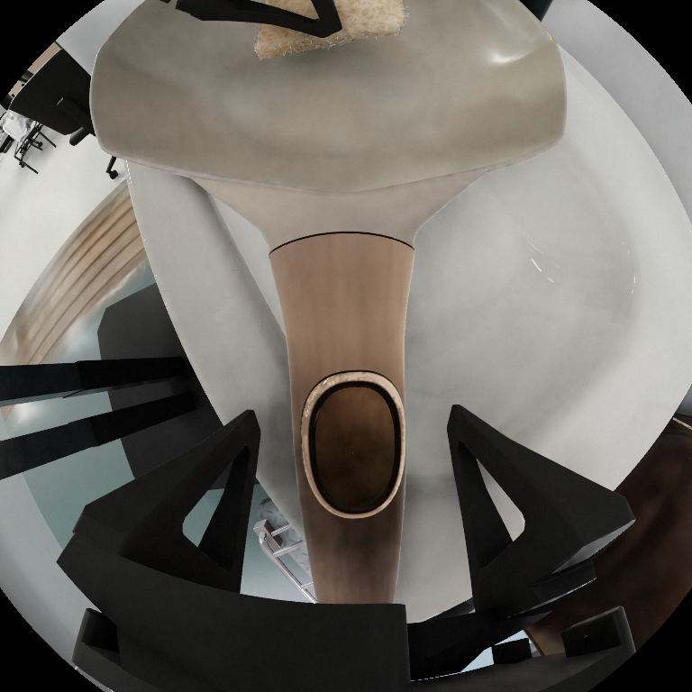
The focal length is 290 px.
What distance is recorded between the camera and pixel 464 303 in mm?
235

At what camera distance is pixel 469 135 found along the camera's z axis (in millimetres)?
150

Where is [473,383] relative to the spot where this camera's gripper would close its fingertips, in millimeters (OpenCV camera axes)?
(87, -3, 78)

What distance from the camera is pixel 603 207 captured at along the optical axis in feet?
0.460

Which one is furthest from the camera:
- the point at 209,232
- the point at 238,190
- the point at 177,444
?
the point at 177,444

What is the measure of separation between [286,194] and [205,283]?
6.6 centimetres

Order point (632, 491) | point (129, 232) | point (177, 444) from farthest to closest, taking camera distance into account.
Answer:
point (129, 232), point (177, 444), point (632, 491)

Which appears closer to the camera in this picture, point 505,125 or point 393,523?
point 393,523

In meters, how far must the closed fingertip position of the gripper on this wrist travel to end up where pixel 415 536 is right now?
0.077

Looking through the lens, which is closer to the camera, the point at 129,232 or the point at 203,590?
the point at 203,590

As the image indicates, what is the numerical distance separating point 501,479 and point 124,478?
4.786 ft

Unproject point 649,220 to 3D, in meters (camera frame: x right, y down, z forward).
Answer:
(0.234, -0.097, 0.120)

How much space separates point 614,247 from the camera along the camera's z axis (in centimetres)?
14.5

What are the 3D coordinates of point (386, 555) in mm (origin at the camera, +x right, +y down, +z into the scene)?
(16, 86, 97)

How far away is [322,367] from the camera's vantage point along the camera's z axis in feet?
0.304

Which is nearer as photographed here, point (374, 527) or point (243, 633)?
point (243, 633)

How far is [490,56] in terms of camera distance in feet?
0.424

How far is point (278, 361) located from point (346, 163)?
13.5 centimetres

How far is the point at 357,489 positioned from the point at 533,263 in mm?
247

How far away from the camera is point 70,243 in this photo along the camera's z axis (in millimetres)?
961

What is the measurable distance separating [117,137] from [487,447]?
0.691 feet

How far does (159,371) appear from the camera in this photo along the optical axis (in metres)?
0.569

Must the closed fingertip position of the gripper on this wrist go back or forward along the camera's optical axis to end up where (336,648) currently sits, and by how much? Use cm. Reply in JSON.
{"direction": "back", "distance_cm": 8.7}

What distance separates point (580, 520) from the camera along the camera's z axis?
0.036 metres

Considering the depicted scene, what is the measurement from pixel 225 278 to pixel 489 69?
0.256 m

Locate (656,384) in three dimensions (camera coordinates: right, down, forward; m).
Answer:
(0.219, 0.027, 0.119)

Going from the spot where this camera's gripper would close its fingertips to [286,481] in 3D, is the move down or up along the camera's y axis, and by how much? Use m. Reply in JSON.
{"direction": "down", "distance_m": 0.035}
